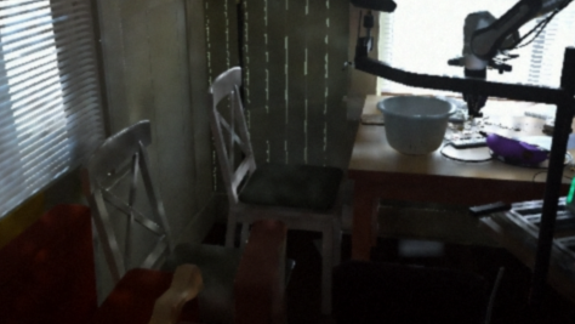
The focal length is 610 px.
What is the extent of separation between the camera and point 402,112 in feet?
7.146

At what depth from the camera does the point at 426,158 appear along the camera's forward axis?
6.734ft

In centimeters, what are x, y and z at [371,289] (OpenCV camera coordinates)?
(14.3, 21.6, 104.9)

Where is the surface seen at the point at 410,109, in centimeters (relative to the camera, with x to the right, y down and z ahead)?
(43.9, -18.6, 218.0)

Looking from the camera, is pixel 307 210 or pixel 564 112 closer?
pixel 564 112

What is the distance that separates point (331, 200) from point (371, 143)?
0.294m

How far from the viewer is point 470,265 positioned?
2824mm

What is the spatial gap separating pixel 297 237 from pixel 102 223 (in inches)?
60.85

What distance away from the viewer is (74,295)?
4.613 feet

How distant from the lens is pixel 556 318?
8.048 feet

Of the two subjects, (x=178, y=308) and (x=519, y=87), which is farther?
(x=178, y=308)

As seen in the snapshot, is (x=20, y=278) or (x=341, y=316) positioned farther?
(x=20, y=278)

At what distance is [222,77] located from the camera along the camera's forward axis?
242.5 centimetres

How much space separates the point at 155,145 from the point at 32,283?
121.5cm

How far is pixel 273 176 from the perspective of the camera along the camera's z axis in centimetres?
254.3

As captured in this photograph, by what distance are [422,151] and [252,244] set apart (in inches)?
35.13

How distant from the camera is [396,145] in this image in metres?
2.051

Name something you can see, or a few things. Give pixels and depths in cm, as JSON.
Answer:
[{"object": "large white container", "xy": [422, 109], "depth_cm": 217.0}, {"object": "chair seat cushion", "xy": [285, 189], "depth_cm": 241.9}]
